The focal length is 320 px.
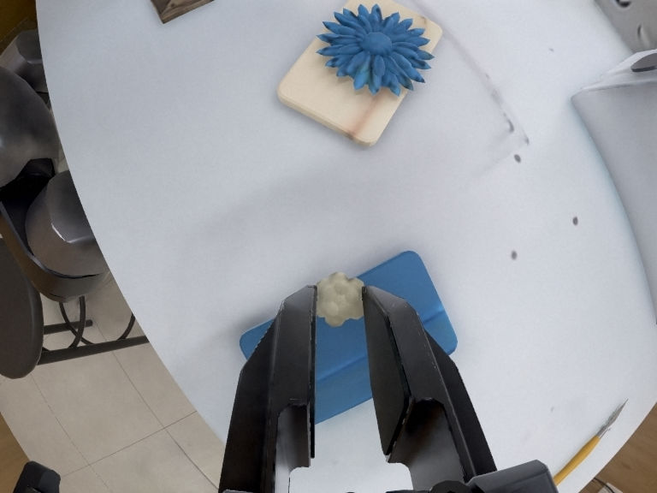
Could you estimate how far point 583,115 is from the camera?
15.4cm

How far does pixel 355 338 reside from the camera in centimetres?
13.9

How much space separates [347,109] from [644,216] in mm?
204

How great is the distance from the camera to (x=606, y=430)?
14.6 cm

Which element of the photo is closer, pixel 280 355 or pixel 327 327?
pixel 280 355

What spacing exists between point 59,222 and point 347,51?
0.224 meters

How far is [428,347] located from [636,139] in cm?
19.1

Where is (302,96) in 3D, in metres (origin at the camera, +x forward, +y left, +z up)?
(0.141, 0.012, 0.071)

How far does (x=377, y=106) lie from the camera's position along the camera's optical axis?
143mm

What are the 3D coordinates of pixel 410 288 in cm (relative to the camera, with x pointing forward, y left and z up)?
(14.0, -3.6, -1.8)

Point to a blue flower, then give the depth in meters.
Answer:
(385, 46), 0.132 meters

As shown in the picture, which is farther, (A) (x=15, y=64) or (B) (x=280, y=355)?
(A) (x=15, y=64)

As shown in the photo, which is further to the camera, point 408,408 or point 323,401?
point 323,401

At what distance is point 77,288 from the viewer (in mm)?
220

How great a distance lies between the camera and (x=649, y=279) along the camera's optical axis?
154 mm

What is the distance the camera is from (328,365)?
138 mm

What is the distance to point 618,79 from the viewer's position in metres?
0.124

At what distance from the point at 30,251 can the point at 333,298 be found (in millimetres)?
249
